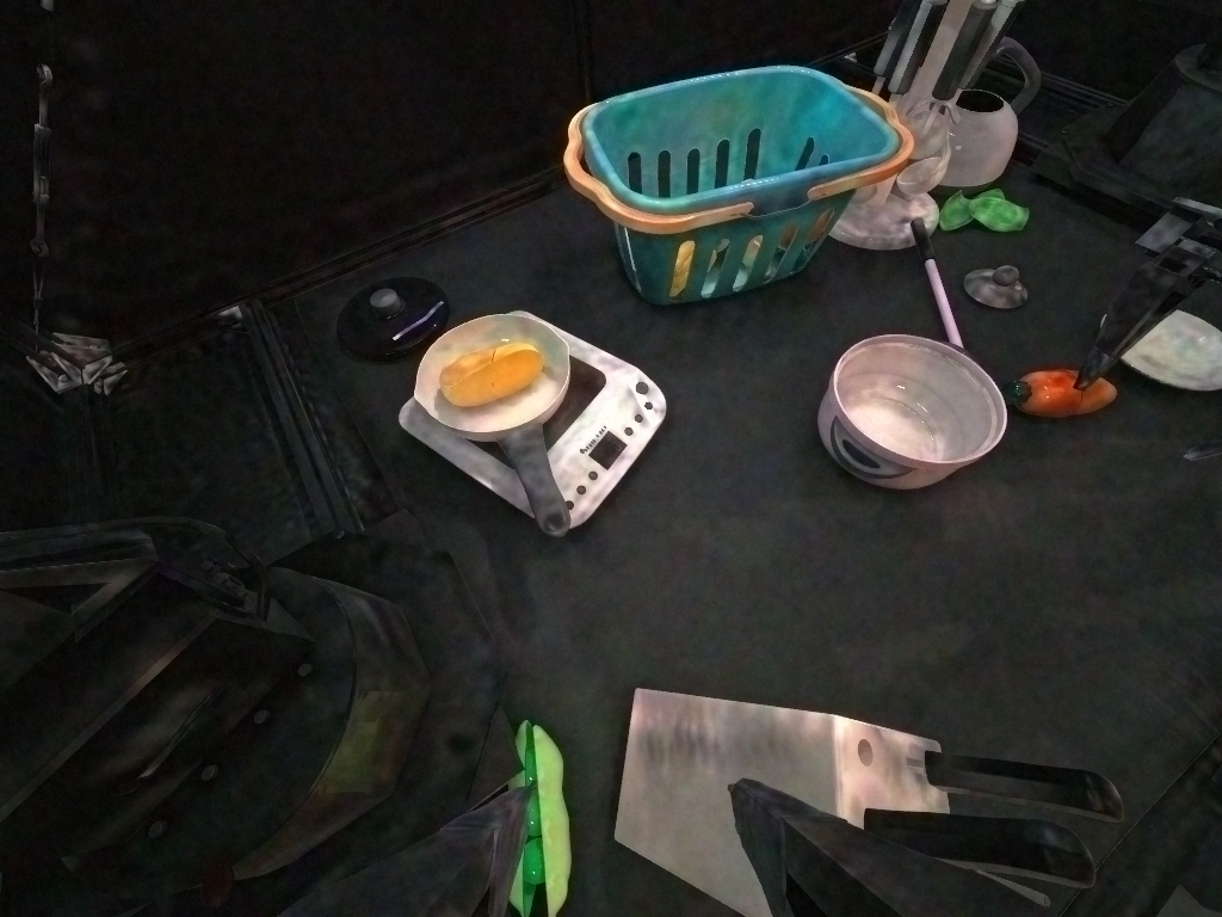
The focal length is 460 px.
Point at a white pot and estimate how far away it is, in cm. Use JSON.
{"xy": [937, 398], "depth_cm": 37.5}
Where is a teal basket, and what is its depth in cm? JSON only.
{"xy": [648, 118], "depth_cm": 43.6}
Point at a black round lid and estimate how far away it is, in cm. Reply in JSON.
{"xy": [395, 324], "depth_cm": 44.9}
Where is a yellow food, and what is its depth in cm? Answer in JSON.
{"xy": [479, 388], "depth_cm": 34.7}
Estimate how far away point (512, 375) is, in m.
0.352
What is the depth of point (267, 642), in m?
0.185
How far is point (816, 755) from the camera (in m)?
0.167
